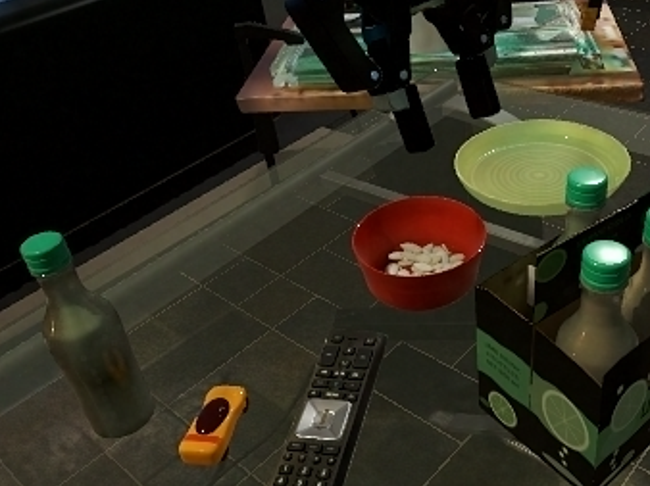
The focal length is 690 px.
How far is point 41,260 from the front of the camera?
45.3cm

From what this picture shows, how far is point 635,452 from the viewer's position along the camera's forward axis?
434 millimetres

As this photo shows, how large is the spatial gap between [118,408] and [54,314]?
0.287 ft

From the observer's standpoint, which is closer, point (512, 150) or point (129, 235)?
point (512, 150)

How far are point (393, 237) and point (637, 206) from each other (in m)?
0.287

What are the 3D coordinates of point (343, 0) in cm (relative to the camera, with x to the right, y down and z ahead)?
(1.0, -12.2, 35.3)

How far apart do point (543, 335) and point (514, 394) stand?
0.235ft

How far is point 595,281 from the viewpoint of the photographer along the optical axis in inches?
14.11

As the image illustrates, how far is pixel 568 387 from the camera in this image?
0.394m

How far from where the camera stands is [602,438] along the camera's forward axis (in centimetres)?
39.4

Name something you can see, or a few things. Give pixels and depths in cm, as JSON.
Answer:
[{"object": "red bowl", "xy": [456, 227], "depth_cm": 64.2}, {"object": "green plate", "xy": [539, 166], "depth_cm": 75.9}, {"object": "small toy", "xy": [210, 437], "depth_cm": 49.5}, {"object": "bottle", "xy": [75, 337], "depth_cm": 47.6}]

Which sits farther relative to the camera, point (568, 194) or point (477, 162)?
point (477, 162)

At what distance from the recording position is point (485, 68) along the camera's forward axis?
399 millimetres

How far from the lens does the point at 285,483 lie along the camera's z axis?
1.452 ft

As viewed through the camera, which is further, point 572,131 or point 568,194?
point 572,131

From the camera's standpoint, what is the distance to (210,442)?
19.25 inches

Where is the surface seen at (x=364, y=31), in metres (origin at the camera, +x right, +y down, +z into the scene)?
(0.023, -0.118, 0.390)

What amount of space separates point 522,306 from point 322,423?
163 millimetres
